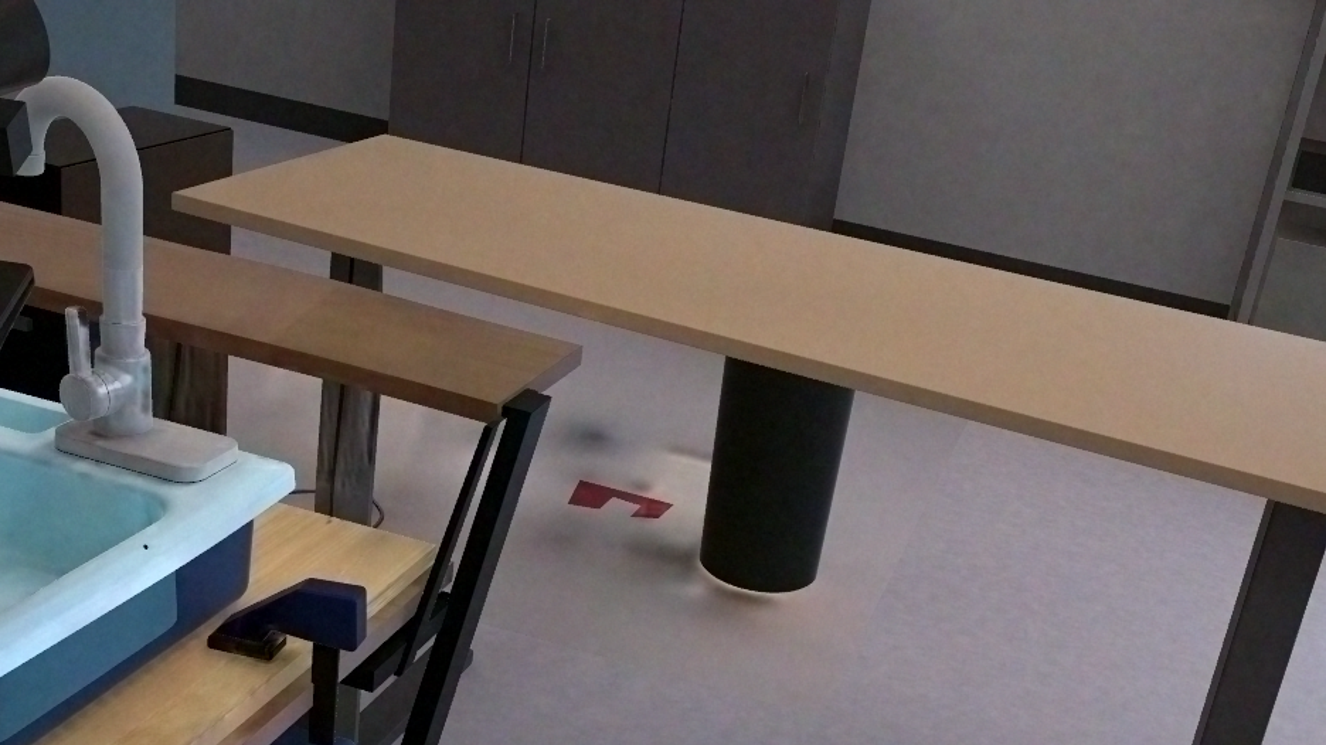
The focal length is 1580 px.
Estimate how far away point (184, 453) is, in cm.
82.5
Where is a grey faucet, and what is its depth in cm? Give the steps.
Location: (179, 461)
Endpoints: (64, 423), (227, 466)
Size in the image = sqrt((227 - 64)**2 + (466 - 423)**2) = 169 px
Physical size ~ 9.0 cm
Distance = focal length * physical size / size in the image = 1580 * 9.0 / 169 = 84.1 cm
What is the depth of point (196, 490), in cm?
80.7
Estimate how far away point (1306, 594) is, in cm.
157.2
